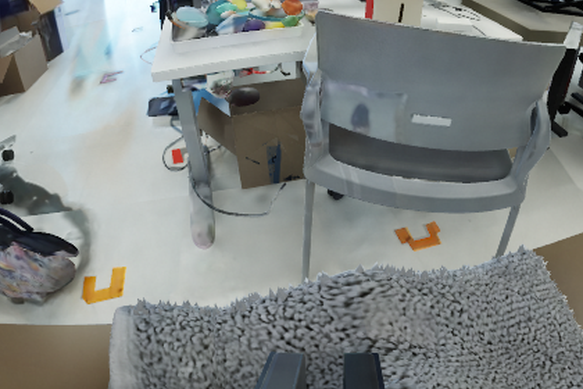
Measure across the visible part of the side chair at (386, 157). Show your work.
Physical span ≈ 48.3 cm
Edge pixels: (305, 146), (528, 178)
Apparent span = √((528 - 305)² + (178 - 146)²) = 225 px
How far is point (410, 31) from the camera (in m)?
0.564
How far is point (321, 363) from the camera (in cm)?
9.3
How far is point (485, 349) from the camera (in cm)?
10.5
